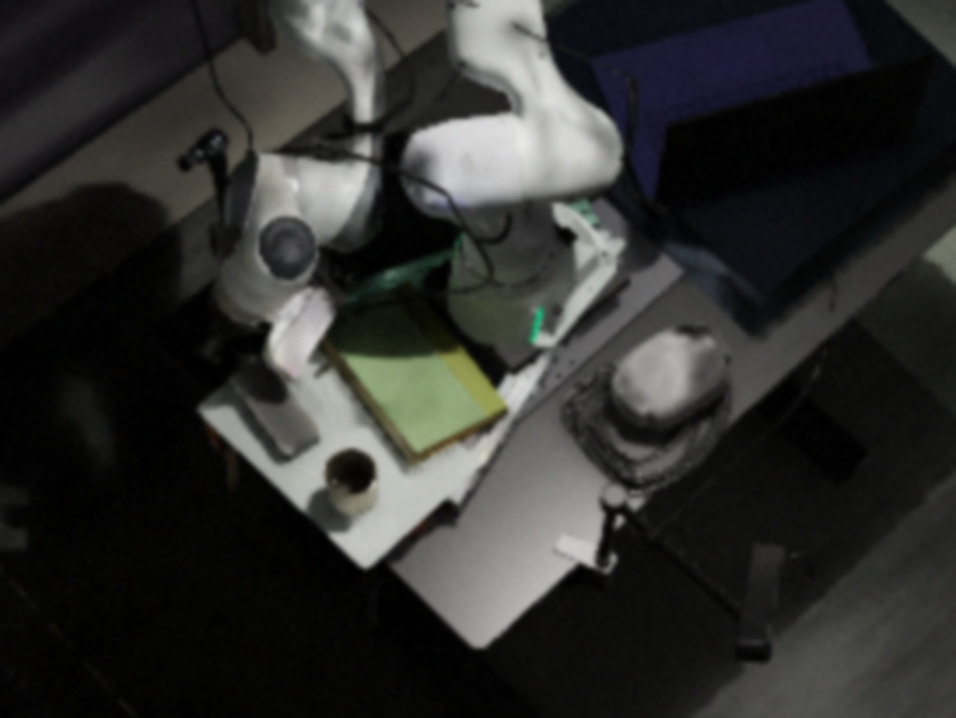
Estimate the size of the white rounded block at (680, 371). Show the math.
Physical span: about 15.7 cm
Opposite edges: (616, 404), (728, 348)
Apparent span = sqrt((728 - 616)^2 + (404 - 348)^2) = 125 px
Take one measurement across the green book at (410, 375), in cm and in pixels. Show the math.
Physical span: about 14.6 cm
Opposite edges: (367, 409), (456, 339)
Apparent span = sqrt((456 - 367)^2 + (409 - 339)^2) = 113 px
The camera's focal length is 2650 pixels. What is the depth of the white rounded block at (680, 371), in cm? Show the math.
Distance from the camera = focal length * physical span / apparent span = 2650 * 15.7 / 125 = 332.8 cm
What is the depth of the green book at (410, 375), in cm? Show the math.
Distance from the camera = focal length * physical span / apparent span = 2650 * 14.6 / 113 = 342.4 cm
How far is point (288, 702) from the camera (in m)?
4.170
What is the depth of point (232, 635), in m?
4.200
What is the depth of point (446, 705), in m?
4.201
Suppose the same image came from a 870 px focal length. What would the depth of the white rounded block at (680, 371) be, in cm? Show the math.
Distance from the camera = focal length * physical span / apparent span = 870 * 15.7 / 125 = 109.3 cm
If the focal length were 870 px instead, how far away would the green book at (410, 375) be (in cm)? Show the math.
Distance from the camera = focal length * physical span / apparent span = 870 * 14.6 / 113 = 112.4 cm
